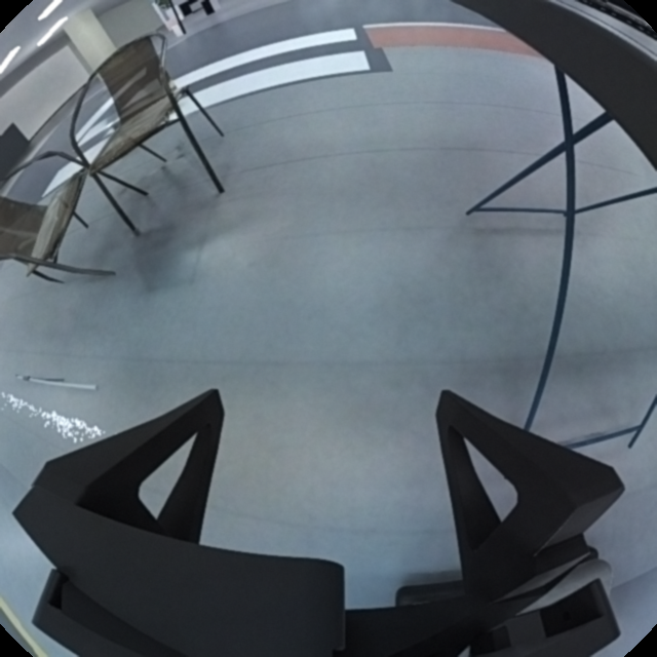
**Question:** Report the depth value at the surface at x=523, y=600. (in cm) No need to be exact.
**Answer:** 5

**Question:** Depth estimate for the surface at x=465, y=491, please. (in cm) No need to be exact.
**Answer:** 9

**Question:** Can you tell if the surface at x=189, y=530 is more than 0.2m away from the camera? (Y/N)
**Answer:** N

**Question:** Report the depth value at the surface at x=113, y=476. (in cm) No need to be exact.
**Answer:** 5

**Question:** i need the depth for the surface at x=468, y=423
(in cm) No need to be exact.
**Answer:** 9

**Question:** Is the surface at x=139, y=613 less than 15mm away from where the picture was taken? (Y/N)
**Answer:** N

